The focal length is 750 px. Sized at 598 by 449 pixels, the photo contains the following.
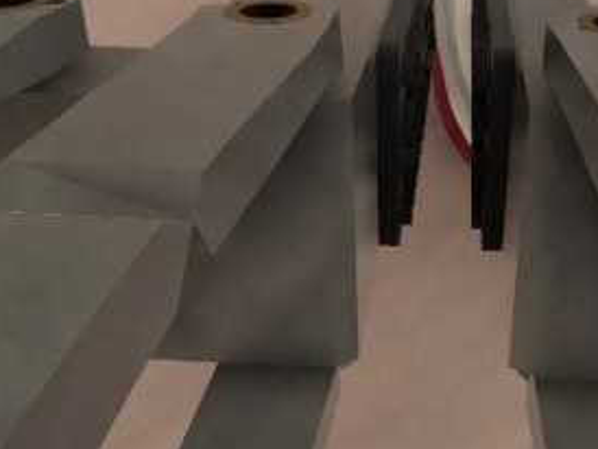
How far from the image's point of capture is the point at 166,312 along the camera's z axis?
2.9cm

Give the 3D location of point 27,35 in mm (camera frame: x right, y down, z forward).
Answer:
(-17, -12, 51)

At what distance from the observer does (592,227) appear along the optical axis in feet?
0.161

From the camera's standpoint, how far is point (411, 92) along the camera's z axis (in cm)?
6.9

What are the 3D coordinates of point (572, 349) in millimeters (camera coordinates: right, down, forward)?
(20, 9, 55)

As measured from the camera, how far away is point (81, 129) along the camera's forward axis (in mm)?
35

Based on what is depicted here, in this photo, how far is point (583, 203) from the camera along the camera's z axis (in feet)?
0.158

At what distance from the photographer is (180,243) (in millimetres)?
30

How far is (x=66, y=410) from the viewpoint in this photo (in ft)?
0.073

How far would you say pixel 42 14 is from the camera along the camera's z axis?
0.052 m

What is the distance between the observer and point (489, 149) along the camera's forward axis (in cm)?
6.4

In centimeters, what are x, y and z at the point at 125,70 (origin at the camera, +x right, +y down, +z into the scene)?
(-0.9, -0.8, 4.2)

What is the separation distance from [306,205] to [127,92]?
17mm
